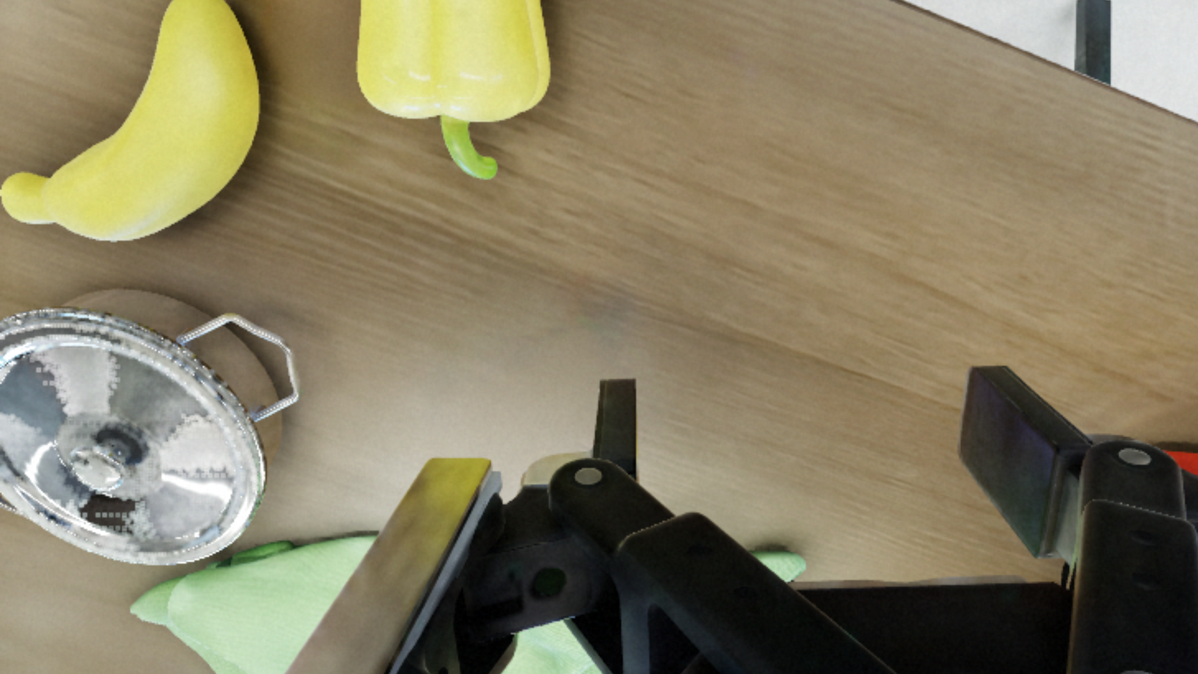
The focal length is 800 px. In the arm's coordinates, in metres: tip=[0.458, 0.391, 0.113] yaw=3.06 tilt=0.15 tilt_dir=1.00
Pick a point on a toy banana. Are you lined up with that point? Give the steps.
Toy banana: at (122, 198)
Where the gripper would land: (760, 240)
Error right in the picture ≈ -0.181 m
Error up in the picture ≈ 0.026 m
Picture right, in the arm's axes = (cos(yaw), sin(yaw)) = (cos(3.06), sin(3.06)) = (-0.997, 0.082)
Picture up, in the arm's axes = (-sin(yaw), cos(yaw)) = (-0.082, -0.997)
Move = error right × picture right + error up × picture up = -0.181 × (-0.997, 0.082) + 0.026 × (-0.082, -0.997) = (0.178, -0.041) m
Target = tip + move = (0.458, 0.391) + (0.178, -0.041) = (0.636, 0.350) m
Distance to move = √(0.178² + (-0.041)²) = 0.183 m
Lined up (within 0.02 m)? 0.183 ≥ 0.02, so no
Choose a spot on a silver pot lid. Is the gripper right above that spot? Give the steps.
Silver pot lid: at (142, 447)
Where the gripper would land: (760, 240)
Error right in the picture ≈ -0.205 m
Error up in the picture ≈ -0.058 m
Picture right, in the arm's axes = (cos(yaw), sin(yaw)) = (cos(3.06), sin(3.06)) = (-0.997, 0.082)
Picture up, in the arm's axes = (-sin(yaw), cos(yaw)) = (-0.082, -0.997)
Move = error right × picture right + error up × picture up = -0.205 × (-0.997, 0.082) + (-0.058) × (-0.082, -0.997) = (0.209, 0.041) m
Target = tip + move = (0.458, 0.391) + (0.209, 0.041) = (0.667, 0.432) m
Distance to move = √(0.209² + 0.041²) = 0.213 m
Lined up (within 0.02 m)? 0.213 ≥ 0.02, so no
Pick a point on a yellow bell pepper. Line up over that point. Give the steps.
Yellow bell pepper: at (480, 14)
Where the gripper would land: (760, 240)
Error right in the picture ≈ -0.070 m
Error up in the picture ≈ 0.072 m
Picture right, in the arm's axes = (cos(yaw), sin(yaw)) = (cos(3.06), sin(3.06)) = (-0.997, 0.082)
Picture up, in the arm's axes = (-sin(yaw), cos(yaw)) = (-0.082, -0.997)
Move = error right × picture right + error up × picture up = -0.070 × (-0.997, 0.082) + 0.072 × (-0.082, -0.997) = (0.064, -0.078) m
Target = tip + move = (0.458, 0.391) + (0.064, -0.078) = (0.522, 0.313) m
Distance to move = √(0.064² + (-0.078)²) = 0.101 m
Lined up before moving (within 0.02 m)? 0.101 ≥ 0.02, so no
